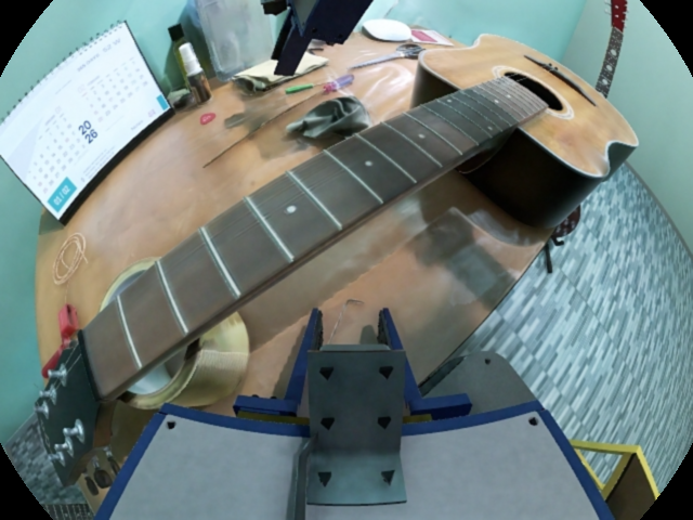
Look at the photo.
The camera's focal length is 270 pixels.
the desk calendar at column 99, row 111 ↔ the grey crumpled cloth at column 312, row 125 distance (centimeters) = 32.1
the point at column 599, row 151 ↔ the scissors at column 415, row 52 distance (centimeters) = 39.0
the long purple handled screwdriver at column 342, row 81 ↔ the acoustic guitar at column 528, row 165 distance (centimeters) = 28.2
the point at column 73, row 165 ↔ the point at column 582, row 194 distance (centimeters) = 61.0
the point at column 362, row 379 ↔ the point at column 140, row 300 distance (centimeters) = 11.0
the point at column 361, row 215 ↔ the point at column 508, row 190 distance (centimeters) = 18.2
